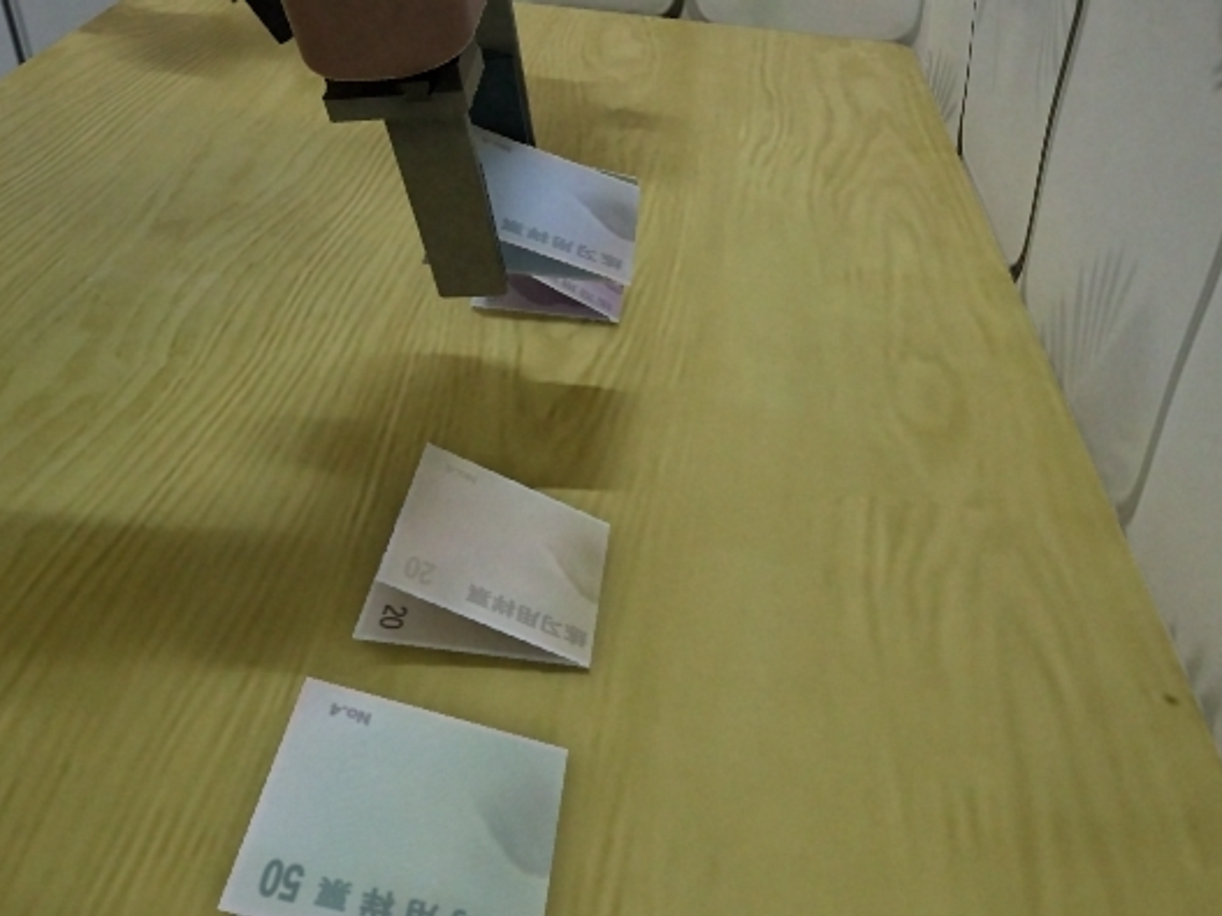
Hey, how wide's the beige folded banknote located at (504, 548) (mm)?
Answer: About 68 mm.
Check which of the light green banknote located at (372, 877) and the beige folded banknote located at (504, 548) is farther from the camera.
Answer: The beige folded banknote.
